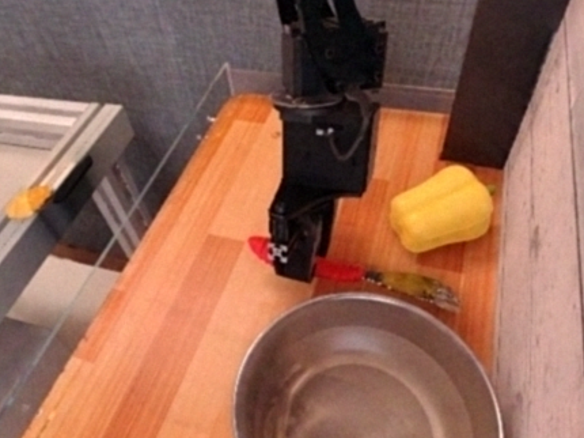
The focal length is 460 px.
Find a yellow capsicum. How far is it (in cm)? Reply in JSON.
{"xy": [438, 200], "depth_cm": 29.5}
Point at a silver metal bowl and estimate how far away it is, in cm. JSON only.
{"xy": [383, 426], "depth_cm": 24.3}
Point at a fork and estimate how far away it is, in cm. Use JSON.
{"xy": [334, 272], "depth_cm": 28.8}
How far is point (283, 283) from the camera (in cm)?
31.7
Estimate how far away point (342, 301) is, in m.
0.247
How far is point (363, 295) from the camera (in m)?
0.244
